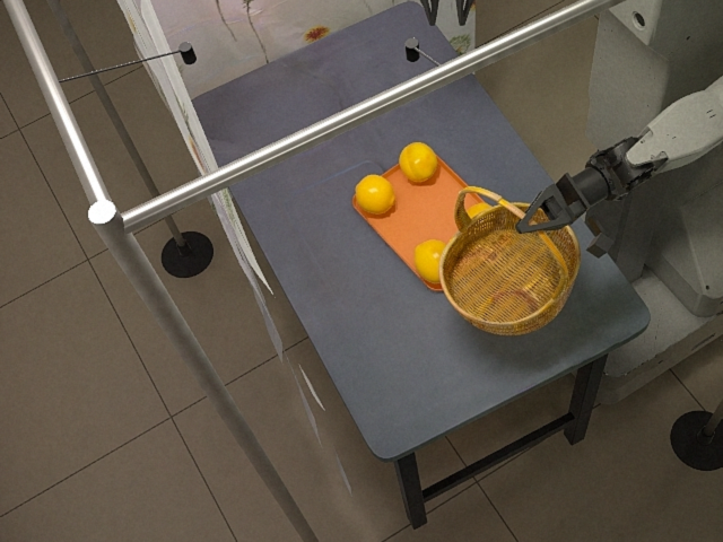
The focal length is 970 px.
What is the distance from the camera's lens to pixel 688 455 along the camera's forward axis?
2455mm

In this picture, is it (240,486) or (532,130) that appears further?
(532,130)

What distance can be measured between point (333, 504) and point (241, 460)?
280mm

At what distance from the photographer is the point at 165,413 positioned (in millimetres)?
2674

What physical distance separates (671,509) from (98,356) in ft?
5.260

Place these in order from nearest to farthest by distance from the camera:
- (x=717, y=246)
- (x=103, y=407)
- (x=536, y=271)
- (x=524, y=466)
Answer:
(x=536, y=271) < (x=717, y=246) < (x=524, y=466) < (x=103, y=407)

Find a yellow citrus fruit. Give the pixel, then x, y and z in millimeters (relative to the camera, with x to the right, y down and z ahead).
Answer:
(374, 191), at (26, -161, 1968)

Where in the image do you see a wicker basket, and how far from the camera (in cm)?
(449, 259), 178.6 cm

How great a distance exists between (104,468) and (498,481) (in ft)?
3.449

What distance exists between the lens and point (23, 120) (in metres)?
3.238

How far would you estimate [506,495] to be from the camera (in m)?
2.468

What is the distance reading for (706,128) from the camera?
5.039 ft

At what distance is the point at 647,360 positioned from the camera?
7.704 feet

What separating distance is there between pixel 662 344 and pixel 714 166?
0.452 m

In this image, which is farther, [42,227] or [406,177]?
[42,227]

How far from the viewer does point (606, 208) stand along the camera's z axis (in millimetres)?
2151

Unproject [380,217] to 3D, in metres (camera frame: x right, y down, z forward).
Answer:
(0.039, -0.112, 2.024)

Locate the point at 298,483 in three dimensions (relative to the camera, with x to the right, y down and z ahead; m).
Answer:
(-0.164, 0.556, 2.539)

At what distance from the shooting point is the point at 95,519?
100.41 inches
